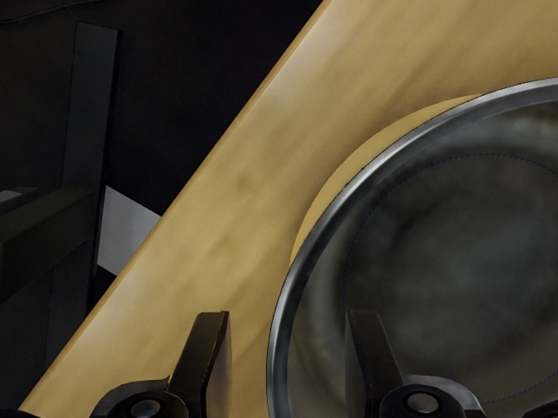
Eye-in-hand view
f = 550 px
Euclidean pixel (x=23, y=354)–pixel (x=227, y=273) (cm) ... 106
distance from camera to pixel (x=139, y=3) (cm) ... 94
estimated depth of pixel (x=227, y=273) (cm) ... 17
camera depth of pixel (x=518, y=65) (cm) ... 15
camera proximity pixel (x=275, y=68) vs pixel (x=41, y=314) ... pixel (x=275, y=68)
pixel (x=344, y=32) distance to camera (cm) ... 15
straight-line distance pixel (x=344, y=32) to pixel (x=139, y=3) (cm) ... 87
pixel (x=23, y=354) depth (cm) ... 108
